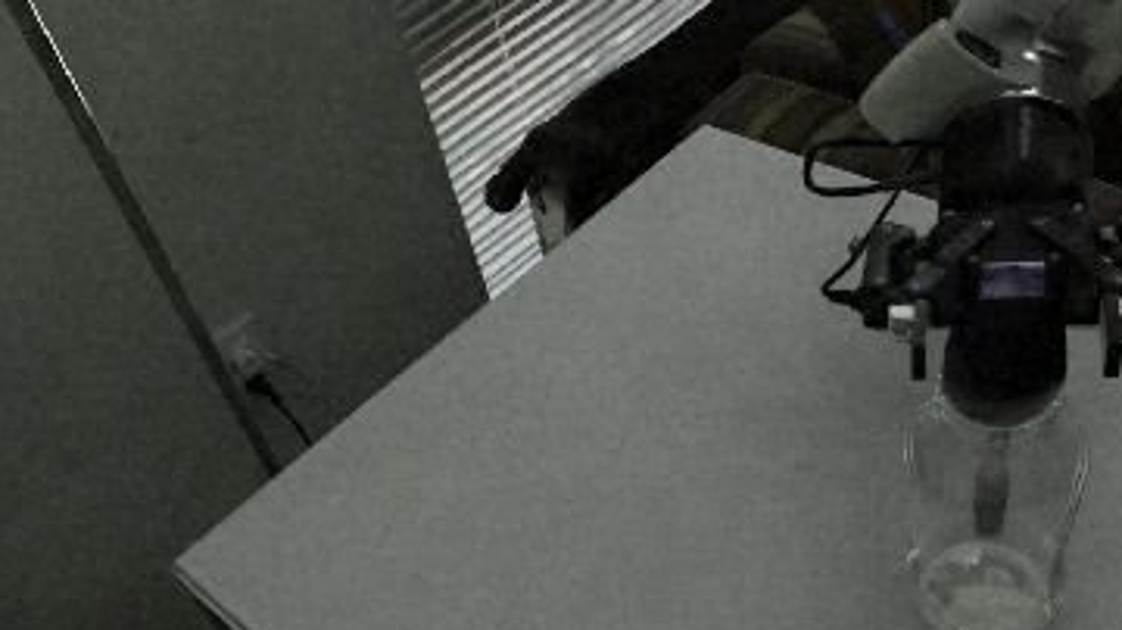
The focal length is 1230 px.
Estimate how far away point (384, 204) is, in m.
1.389
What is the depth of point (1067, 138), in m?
0.649
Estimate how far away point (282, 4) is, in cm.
119.3
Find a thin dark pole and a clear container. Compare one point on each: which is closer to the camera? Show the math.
Thin dark pole: pixel (67, 95), depth ≈ 79.0 cm
Clear container: pixel (1005, 591), depth ≈ 65.7 cm
Comparison: 65.7 < 79.0
Closer to the camera: clear container
